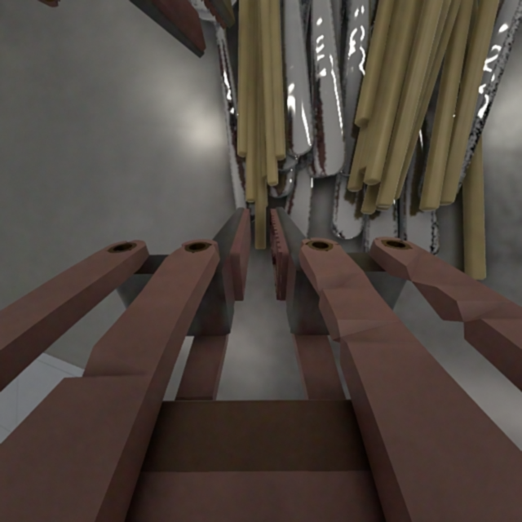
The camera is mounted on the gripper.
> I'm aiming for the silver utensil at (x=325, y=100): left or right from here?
Right
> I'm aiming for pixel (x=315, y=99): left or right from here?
Right
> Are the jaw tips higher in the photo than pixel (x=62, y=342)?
Yes
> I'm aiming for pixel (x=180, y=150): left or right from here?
Left
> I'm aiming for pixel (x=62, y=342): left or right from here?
Left
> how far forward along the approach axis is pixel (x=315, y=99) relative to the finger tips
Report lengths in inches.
1.0 in
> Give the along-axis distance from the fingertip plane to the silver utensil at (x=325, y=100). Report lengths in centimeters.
2.3 cm
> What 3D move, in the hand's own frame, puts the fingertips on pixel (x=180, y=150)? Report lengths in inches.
2.4 in to the left, 1.6 in up, 2.5 in forward
